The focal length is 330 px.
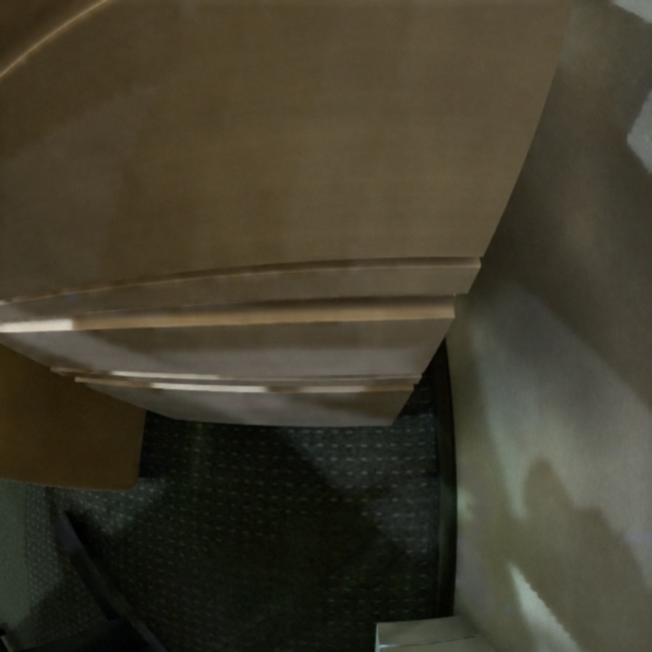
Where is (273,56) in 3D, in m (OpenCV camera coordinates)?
(-0.010, -0.050, 0.047)

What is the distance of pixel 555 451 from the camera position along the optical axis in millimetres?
191

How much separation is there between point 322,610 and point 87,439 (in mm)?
498

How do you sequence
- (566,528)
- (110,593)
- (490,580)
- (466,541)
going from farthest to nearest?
(110,593) > (466,541) > (490,580) > (566,528)

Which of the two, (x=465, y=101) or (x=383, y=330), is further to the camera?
(x=383, y=330)

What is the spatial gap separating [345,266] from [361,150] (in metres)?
0.050

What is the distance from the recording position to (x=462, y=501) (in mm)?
398

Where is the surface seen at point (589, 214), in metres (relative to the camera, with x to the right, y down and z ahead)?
(0.161, -0.068, 0.150)

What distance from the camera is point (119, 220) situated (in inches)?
3.43

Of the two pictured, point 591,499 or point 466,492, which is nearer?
point 591,499

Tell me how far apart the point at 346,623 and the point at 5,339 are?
65.6 cm

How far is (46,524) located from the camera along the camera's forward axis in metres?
0.529

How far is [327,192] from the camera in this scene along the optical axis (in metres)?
0.081

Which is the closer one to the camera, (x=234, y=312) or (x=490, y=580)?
(x=234, y=312)

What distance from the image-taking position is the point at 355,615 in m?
0.430

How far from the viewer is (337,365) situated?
21.6 cm

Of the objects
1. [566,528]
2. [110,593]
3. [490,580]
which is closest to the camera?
[566,528]

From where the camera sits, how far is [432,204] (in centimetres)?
8.3

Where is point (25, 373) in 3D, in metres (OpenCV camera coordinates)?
(-0.390, 0.062, 0.302)

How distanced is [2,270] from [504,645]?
1.574ft

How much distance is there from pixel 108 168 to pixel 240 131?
0.129 feet

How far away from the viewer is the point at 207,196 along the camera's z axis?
3.21 inches

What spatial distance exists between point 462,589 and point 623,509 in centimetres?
35.1
